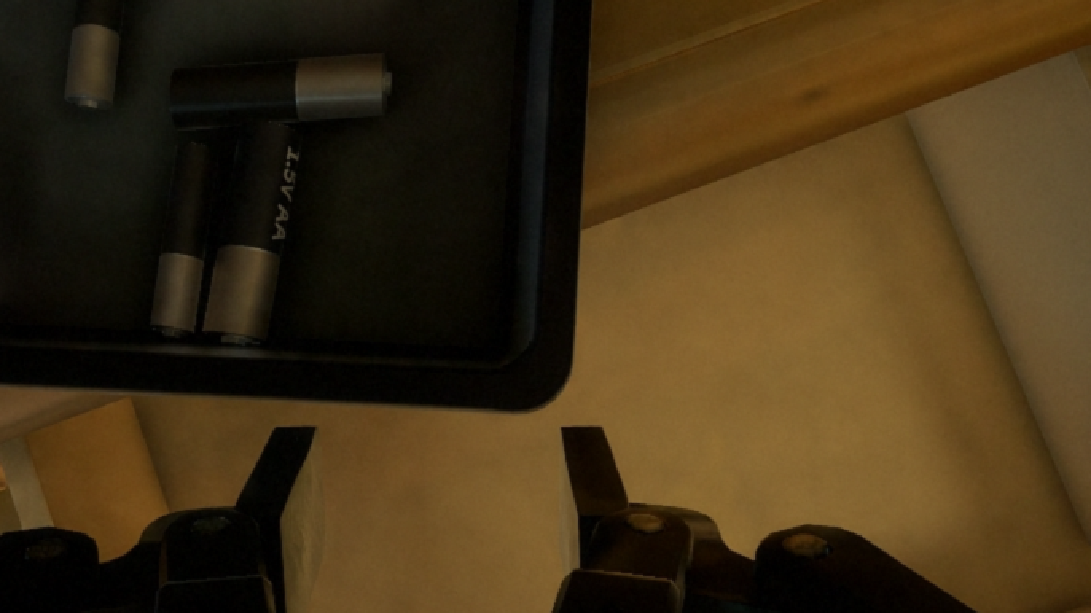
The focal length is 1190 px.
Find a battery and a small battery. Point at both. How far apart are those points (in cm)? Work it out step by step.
Battery: at (249, 220), depth: about 26.4 cm
Small battery: at (86, 78), depth: about 27.2 cm
Gap across the image: about 5.1 cm
Depth gap = 27.2 - 26.4 = 0.8 cm
Distance = sqrt(gap across the image^2 + depth gap^2) = sqrt(5.1^2 + 0.8^2) = 5.2 cm
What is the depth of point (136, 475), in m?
0.416
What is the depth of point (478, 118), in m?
0.281
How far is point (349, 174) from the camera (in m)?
0.279
